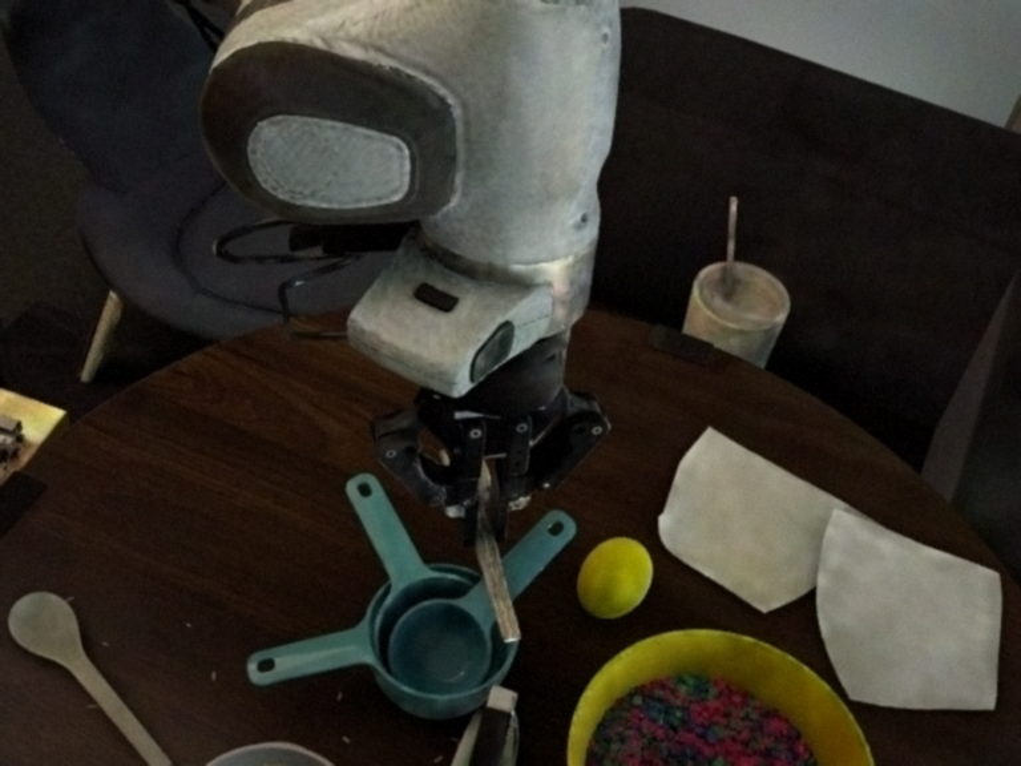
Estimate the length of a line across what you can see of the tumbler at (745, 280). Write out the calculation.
Real size: about 12.1 cm
Edges: (710, 265), (789, 300)
Apparent size = sqrt((789 - 710)^2 + (300 - 265)^2) = 86 px
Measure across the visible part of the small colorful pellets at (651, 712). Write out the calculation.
Real size: about 3.8 cm
Edges: (636, 686), (668, 741)
Apparent size = sqrt((668 - 636)^2 + (741 - 686)^2) = 64 px
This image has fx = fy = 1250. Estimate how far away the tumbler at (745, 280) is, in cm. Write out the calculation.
Depth = focal length * real size / apparent size = 1250 * 12.1 / 86 = 175.9 cm
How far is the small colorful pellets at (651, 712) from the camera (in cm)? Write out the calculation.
Depth = focal length * real size / apparent size = 1250 * 3.8 / 64 = 74.2 cm
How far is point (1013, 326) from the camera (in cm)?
158.4
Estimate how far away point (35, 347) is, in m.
2.34
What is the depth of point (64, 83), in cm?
194.4
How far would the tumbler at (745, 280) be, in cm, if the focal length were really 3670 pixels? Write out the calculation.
Depth = focal length * real size / apparent size = 3670 * 12.1 / 86 = 516.4 cm
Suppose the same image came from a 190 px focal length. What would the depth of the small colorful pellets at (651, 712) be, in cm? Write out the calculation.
Depth = focal length * real size / apparent size = 190 * 3.8 / 64 = 11.3 cm
